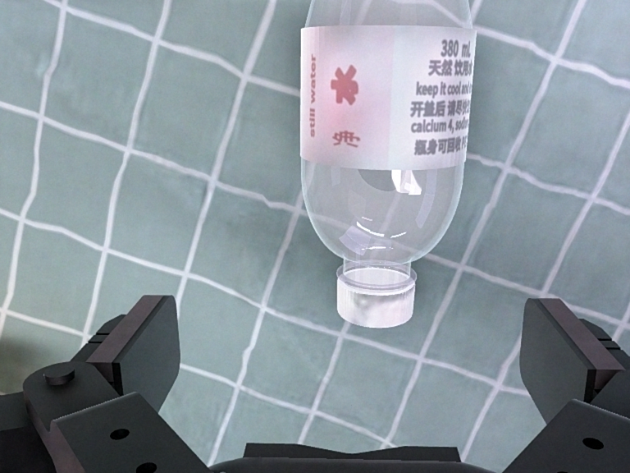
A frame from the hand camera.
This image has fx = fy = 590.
Comparing how far the clear plastic water bottle at (404,190) and the point at (4,319) are from the camera, the nearer is the clear plastic water bottle at (404,190).
Comparing how far the point at (523,64) and the point at (239,417) are from the camera, the nearer is the point at (523,64).
Comparing how far the point at (133,366) and the point at (160,5) are from the camera, the nearer is the point at (133,366).
